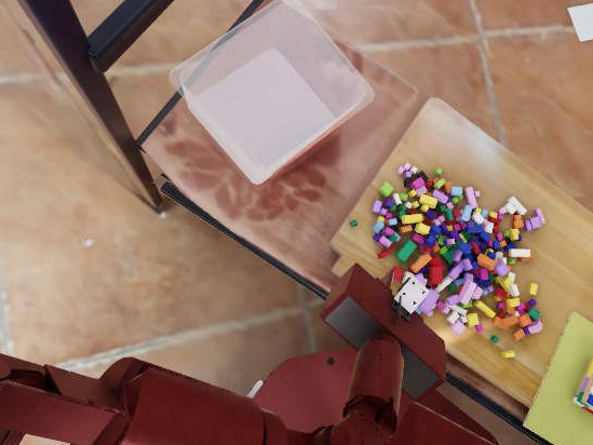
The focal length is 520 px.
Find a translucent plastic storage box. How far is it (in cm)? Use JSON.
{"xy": [254, 96], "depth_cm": 76.3}
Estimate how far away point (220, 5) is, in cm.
126.4
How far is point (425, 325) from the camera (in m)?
0.599
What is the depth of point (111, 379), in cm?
31.2
